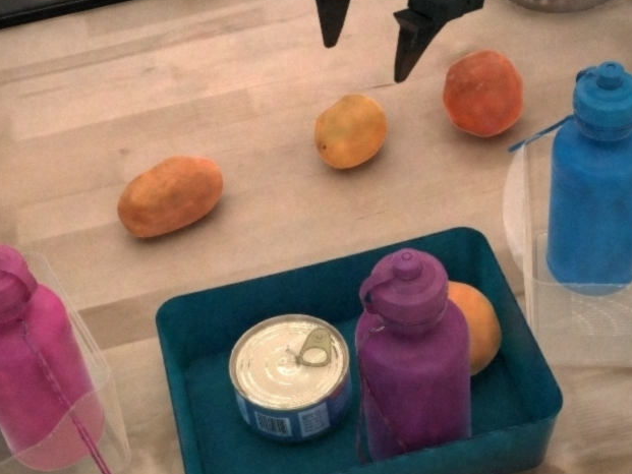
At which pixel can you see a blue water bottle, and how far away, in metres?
(594, 170), 0.830 metres

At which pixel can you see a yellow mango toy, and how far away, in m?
(363, 124), 1.029 m

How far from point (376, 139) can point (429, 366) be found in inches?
14.13

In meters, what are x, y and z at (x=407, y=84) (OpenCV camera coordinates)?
(0.087, -0.144, 1.133)

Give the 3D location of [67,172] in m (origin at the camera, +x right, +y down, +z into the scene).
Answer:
(-0.227, -0.059, 1.095)

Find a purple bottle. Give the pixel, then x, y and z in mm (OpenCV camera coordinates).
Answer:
[420,398], at (65, 101, 746)

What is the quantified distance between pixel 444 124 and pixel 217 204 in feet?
0.72

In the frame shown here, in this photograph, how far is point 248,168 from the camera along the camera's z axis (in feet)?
3.52

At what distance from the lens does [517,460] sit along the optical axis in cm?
80.7

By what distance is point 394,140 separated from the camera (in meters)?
1.08

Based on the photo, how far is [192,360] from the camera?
0.92 meters

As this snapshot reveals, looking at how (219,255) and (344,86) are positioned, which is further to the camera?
(344,86)

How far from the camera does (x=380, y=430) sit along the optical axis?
0.79 metres

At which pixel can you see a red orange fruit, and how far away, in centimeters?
(477, 83), 102.8 centimeters

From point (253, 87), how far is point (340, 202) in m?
0.19

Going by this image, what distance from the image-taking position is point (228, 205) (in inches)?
41.04

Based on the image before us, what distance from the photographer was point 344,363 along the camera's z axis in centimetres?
85.4

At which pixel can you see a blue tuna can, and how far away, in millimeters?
[283, 380], 850 millimeters

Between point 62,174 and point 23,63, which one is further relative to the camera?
point 23,63

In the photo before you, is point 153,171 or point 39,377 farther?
point 153,171

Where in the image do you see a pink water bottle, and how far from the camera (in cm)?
(30, 372), 77.9 cm

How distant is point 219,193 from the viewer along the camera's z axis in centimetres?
102.5

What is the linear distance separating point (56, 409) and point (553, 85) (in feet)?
1.83
